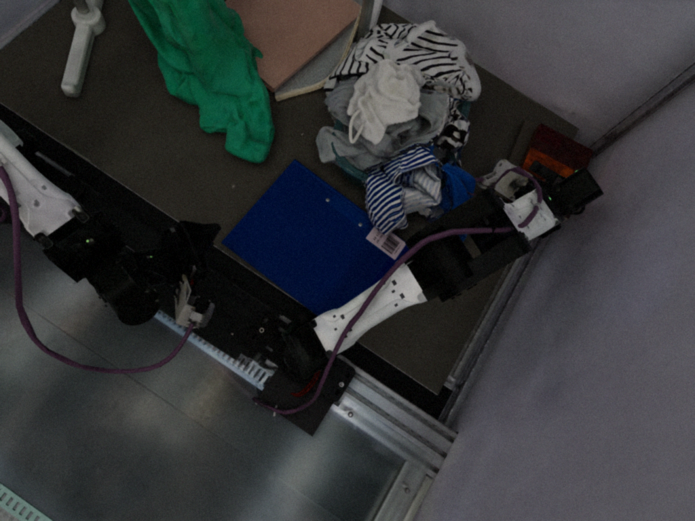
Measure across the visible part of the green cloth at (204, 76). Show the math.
True size ≈ 21.4 cm
Edge pixels: (169, 92), (260, 52)
Apparent size = √((260 - 169)² + (92 - 52)²) = 99 px
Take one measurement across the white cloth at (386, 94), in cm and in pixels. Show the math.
True size ≈ 14.8 cm
Edge pixels: (376, 145), (393, 61)
Apparent size = √((393 - 376)² + (145 - 61)²) = 86 px
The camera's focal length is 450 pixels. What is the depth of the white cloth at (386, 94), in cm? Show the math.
Distance = focal length × true size / apparent size = 450 × 14.8 / 86 = 77.4 cm
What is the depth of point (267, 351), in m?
0.81
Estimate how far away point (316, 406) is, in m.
0.81
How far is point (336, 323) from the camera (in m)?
0.66
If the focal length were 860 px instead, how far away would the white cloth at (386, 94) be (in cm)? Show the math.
Distance = focal length × true size / apparent size = 860 × 14.8 / 86 = 148.0 cm
